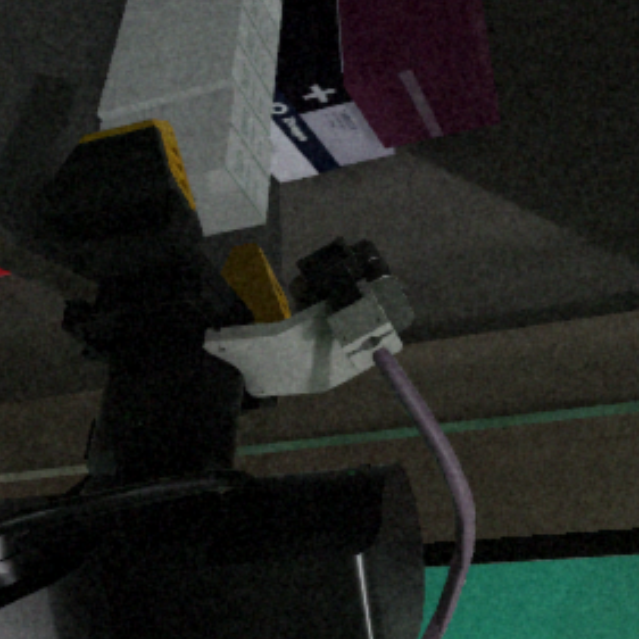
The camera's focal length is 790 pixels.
please estimate depth for the spot at 430,48
I need it in inches. Roughly is fine. Reply in plain English. Answer: 19 inches.
What's the camera's distance to the purple box @ 421,64 in inches? Roughly is fine. Reply in plain English. Answer: 19 inches, roughly.
Is the spot at 185,69 or the spot at 321,1 the nearer one? Reply in plain English. Answer: The spot at 185,69 is in front.
For this photo, is the spot at 385,205 or the spot at 69,205 closer to the camera? Reply in plain English. Answer: The spot at 69,205 is the nearer one.
